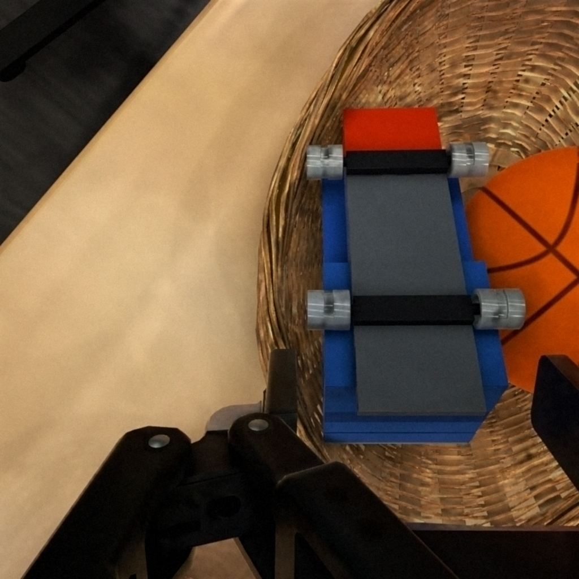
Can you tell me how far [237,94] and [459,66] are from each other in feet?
0.296

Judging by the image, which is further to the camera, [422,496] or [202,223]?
[202,223]

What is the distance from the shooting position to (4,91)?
118.7cm

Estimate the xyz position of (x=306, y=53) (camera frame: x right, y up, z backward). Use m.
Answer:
(0.007, 0.098, -0.249)

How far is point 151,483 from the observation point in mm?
100

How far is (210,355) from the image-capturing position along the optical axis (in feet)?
0.811

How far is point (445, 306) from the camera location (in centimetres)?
16.5

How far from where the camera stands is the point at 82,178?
24.0cm

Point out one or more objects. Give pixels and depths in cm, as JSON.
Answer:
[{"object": "blue toy brick train", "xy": [378, 388], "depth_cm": 15.6}]

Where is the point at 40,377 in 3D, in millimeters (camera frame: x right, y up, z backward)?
(-99, -35, -240)

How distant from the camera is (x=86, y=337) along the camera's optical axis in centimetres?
24.1

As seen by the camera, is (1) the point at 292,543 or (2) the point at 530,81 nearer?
(1) the point at 292,543

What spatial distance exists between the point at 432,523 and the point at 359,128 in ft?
0.479

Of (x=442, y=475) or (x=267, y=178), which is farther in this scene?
(x=267, y=178)

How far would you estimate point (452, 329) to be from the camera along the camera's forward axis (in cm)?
16.4

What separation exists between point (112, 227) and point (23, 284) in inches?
1.63

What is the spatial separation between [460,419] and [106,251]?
14.9cm

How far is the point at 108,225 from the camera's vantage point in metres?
0.241
